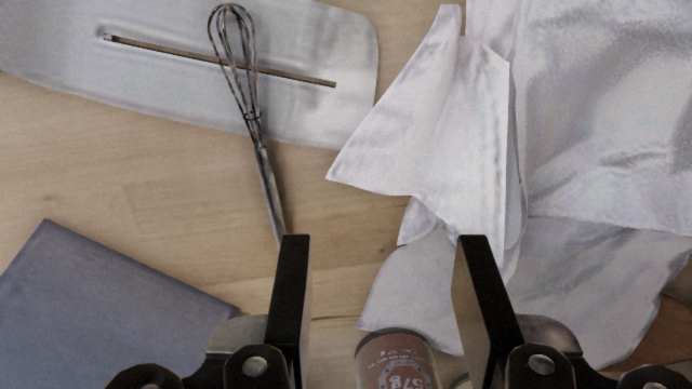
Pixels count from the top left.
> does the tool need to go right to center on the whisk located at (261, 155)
no
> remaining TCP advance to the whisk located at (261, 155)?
104 mm
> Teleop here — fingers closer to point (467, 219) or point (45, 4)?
point (467, 219)
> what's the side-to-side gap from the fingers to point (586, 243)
right by 112 mm
